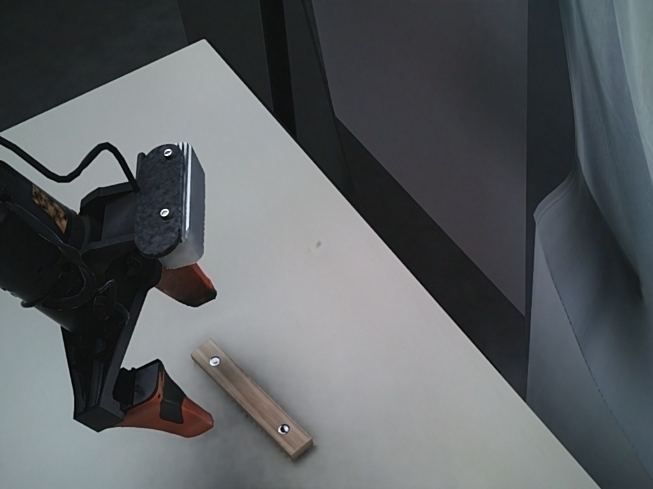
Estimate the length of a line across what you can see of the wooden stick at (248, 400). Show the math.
True size: about 1.9 cm
Endpoints: (241, 408), (261, 388)
Size in pixels = sqrt((261 - 241)^2 + (408 - 388)^2) = 28 px
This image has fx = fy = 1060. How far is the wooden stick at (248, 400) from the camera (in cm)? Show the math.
Depth = focal length * true size / size in pixels = 1060 * 1.9 / 28 = 71.9 cm
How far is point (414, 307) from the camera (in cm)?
75.3
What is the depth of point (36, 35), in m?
2.196
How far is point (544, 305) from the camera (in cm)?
117.8
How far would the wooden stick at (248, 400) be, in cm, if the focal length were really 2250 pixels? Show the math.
Depth = focal length * true size / size in pixels = 2250 * 1.9 / 28 = 152.7 cm
